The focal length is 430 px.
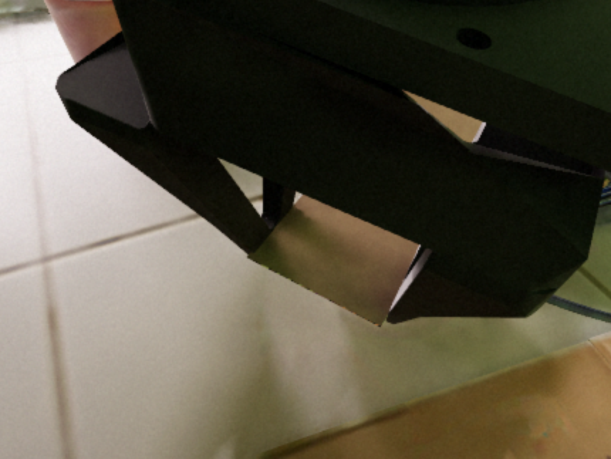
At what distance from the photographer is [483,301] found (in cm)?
6.6

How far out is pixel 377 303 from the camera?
0.125 m

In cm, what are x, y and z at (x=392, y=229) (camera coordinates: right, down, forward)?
(1.4, 0.0, 6.4)

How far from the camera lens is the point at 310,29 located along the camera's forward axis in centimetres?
5.1

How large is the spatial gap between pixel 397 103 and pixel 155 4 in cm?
3.1

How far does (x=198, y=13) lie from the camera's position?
0.184 ft

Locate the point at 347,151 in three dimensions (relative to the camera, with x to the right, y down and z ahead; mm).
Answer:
(7, -10, 62)

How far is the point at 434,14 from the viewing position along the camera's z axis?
48 mm

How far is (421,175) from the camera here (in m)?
0.058

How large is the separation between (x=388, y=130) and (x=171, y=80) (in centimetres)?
3.1

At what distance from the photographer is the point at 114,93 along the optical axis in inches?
3.29

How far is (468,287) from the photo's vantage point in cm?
6.4

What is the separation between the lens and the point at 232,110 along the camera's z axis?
0.066 m

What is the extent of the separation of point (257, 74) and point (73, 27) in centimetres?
34.6

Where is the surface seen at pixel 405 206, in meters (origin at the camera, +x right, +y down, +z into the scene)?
(0.015, -0.003, 0.061)
